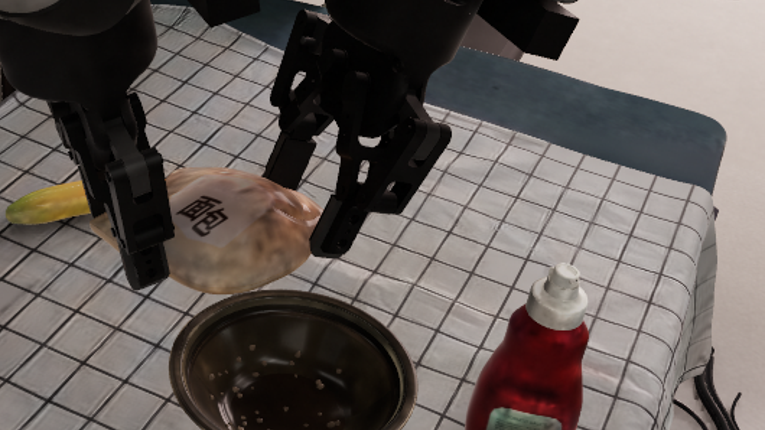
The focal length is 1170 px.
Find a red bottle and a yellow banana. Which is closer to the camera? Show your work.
Red bottle: pixel (540, 375), depth ≈ 80.4 cm
Yellow banana: pixel (41, 202), depth ≈ 103.4 cm
Depths: 80.4 < 103.4
Answer: red bottle
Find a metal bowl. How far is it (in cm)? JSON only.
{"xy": [342, 364], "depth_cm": 66.8}
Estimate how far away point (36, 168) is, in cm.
112.4
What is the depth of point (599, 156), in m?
1.257
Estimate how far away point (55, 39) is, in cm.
51.4
